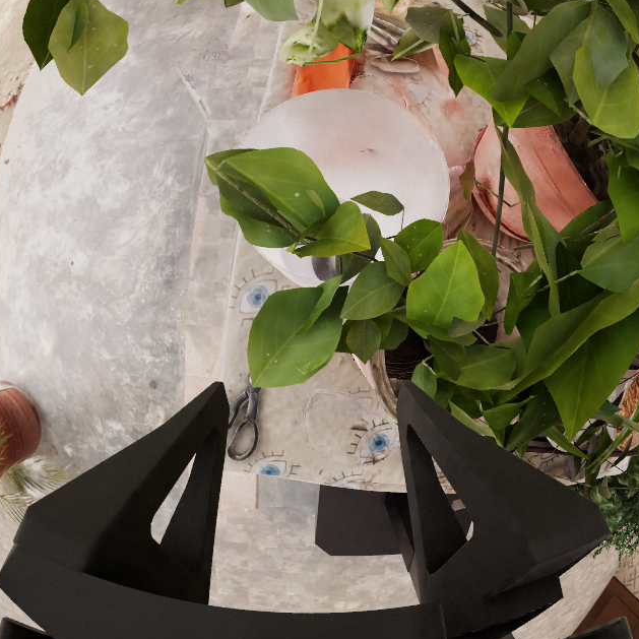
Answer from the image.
Of the surface at (163, 472) and the surface at (410, 571), the camera is closer to the surface at (163, 472).
The black scissors at (244, 398) are at a depth of 0.427m.
Judging by eye, the green leafy plant at (582, 319) is 0.124m from the camera.
Judging by eye, the surface at (553, 383) is 0.151m from the camera.
The surface at (425, 120) sits 0.415m from the camera.
Comparing the surface at (304, 193) and the terracotta pot at (14, 436), the smaller distance from the camera belongs to the surface at (304, 193).
